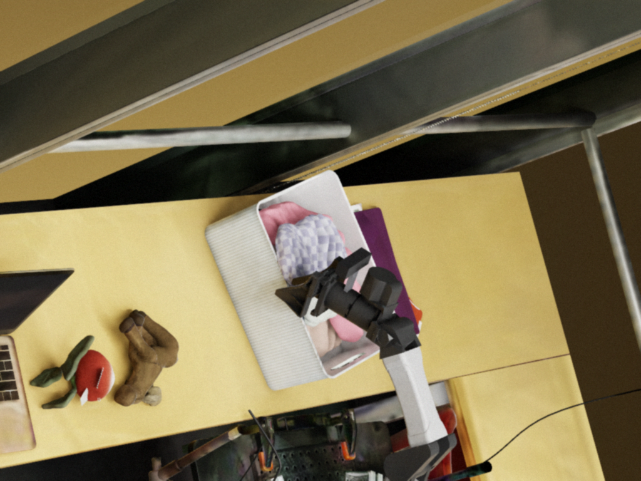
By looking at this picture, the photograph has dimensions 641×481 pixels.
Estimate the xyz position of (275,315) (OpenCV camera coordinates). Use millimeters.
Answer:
(-90, 150, 4584)

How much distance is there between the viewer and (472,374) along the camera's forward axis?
5.21 metres

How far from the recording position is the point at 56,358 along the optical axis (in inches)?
166.88

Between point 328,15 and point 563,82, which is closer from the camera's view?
point 328,15

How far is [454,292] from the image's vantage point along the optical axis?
522.3 cm

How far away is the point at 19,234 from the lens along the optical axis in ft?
13.96

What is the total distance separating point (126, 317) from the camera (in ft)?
14.20

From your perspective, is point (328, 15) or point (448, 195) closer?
point (328, 15)

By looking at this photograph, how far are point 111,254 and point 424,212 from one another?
1028 millimetres

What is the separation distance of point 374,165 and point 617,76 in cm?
77.3

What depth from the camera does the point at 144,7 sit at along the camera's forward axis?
375.5 cm

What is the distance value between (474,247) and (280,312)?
0.89 metres

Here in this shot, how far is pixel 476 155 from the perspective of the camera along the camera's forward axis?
577.5 centimetres

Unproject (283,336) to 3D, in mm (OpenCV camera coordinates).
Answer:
(-75, 191, 4589)

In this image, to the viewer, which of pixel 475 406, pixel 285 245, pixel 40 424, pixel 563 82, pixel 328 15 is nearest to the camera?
pixel 328 15

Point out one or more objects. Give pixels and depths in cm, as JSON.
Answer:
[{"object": "red plush vegetable", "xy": [86, 378], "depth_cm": 421.0}, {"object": "brown plush toy", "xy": [153, 341], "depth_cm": 439.3}]

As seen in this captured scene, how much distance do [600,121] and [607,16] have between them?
3.822ft

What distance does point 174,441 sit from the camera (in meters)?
5.50
